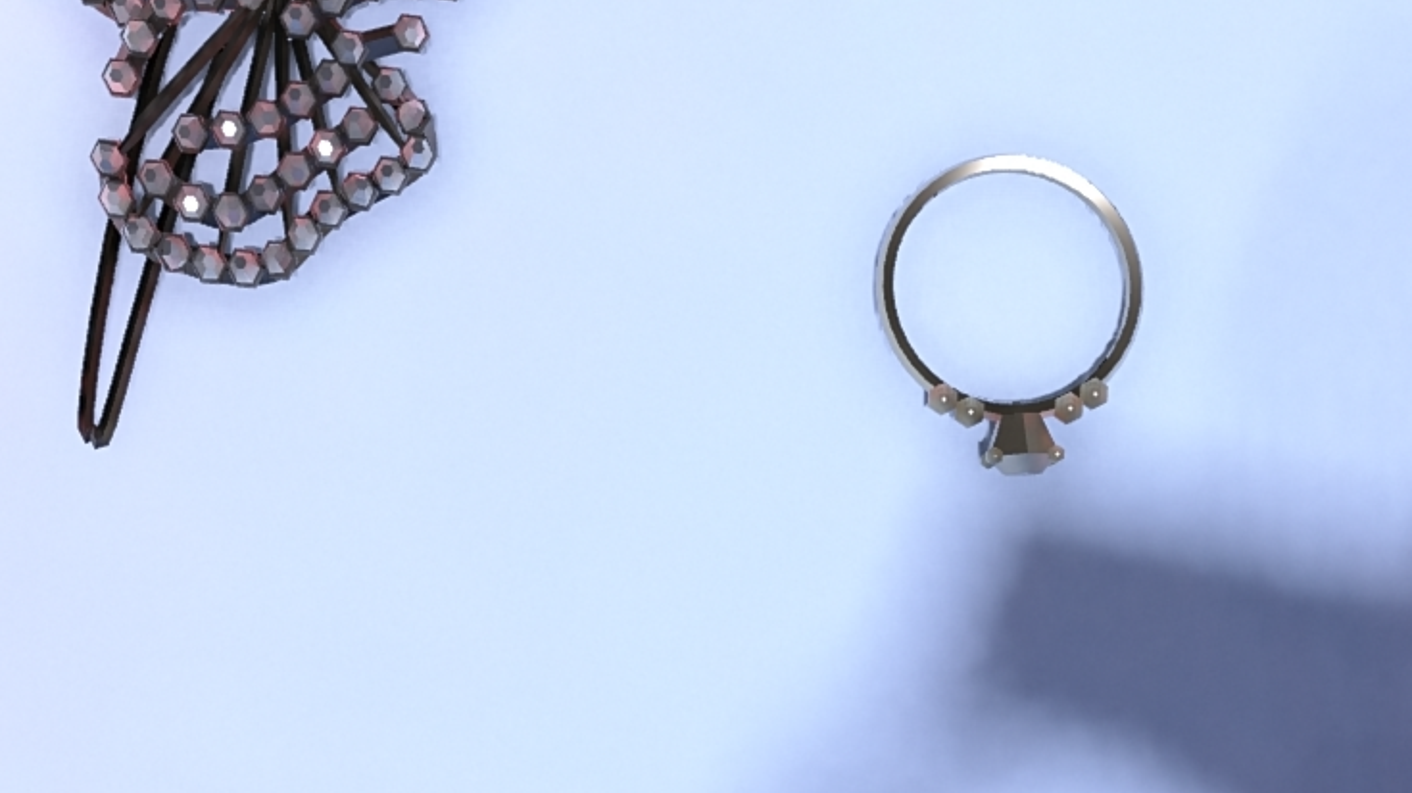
width (the ring): 0.8 inches.
Euclidean the ring seen at (1022,429)–the beaded hairpin seen at (141,41): 2.6 inches.
